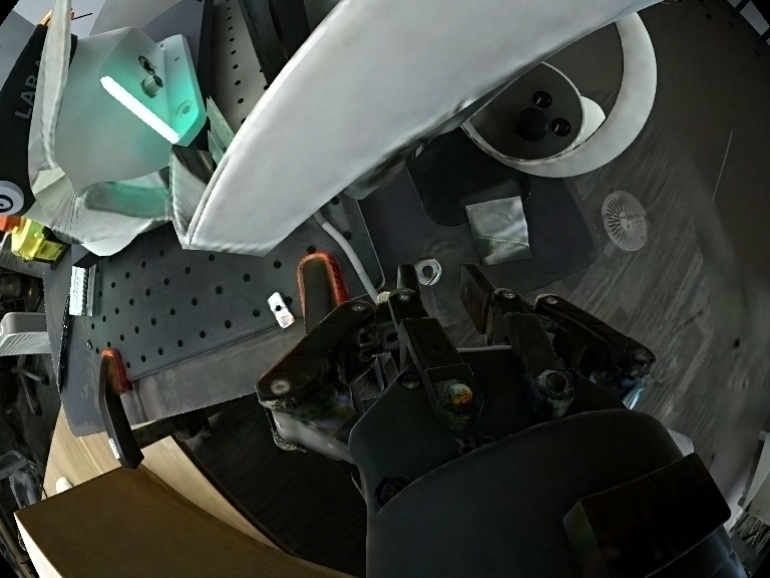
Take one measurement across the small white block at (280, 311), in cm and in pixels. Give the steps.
Real span ~ 2.2 cm
Edges: (271, 295), (288, 325)
Span in the image = sqrt((288 - 271)**2 + (325 - 295)**2) = 34 px
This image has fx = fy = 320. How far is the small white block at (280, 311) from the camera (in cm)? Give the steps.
Depth = focal length * real span / span in the image = 320 * 2.2 / 34 = 20.7 cm
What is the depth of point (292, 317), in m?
0.200
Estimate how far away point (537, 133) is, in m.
0.130
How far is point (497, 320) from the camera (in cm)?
11.7
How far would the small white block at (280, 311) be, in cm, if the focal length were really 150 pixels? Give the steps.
Depth = focal length * real span / span in the image = 150 * 2.2 / 34 = 9.7 cm
